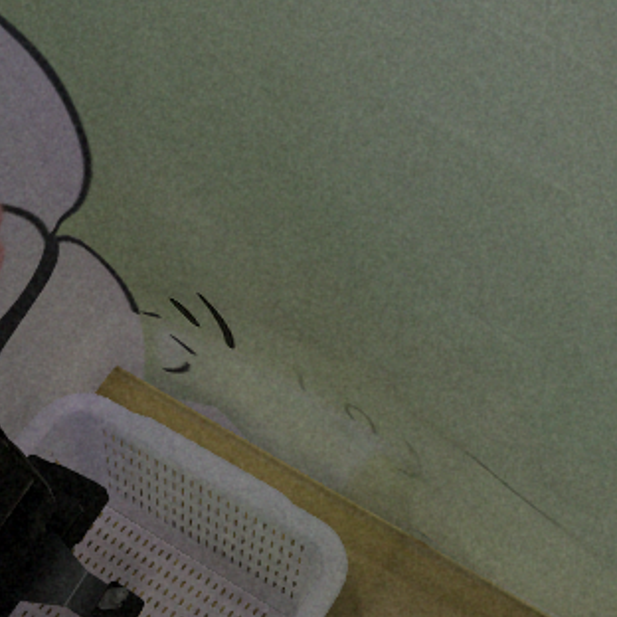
Operator: How far is point <26, 507> from me, looking through this camera? I need it in centimetres. Digits only.
Robot: 71.6
Operator: quick q: point <58, 402> under 60 centimetres from the cam? Return a boolean.
Robot: false
Operator: Let me know the depth of point <169, 469>. I need it in centimetres. Digits only.
Robot: 88.1
Operator: Find the depth of point <131, 536>. I need it in centimetres. Digits only.
Robot: 94.2
Operator: For this image, is point <157, 598> less than 170 centimetres away from the camera? Return a boolean.
Robot: true
Operator: Let me know whether point <214, 536> is farther from the camera than 40 centimetres. Return a boolean.
Robot: true
